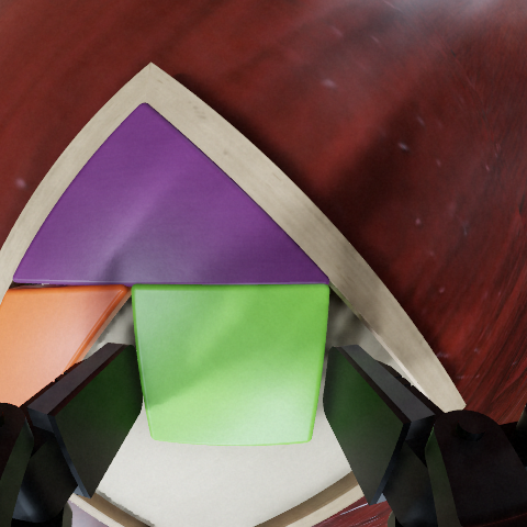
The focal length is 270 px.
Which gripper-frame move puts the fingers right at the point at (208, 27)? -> Left 0.009 m; up 0.114 m; forward 0.014 m
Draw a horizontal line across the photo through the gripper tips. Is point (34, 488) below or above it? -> Below
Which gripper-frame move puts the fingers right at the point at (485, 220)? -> Right 0.099 m; up 0.048 m; forward 0.014 m
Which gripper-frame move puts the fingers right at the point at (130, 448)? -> Left 0.038 m; down 0.037 m; forward 0.009 m
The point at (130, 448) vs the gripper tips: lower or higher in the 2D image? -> Lower
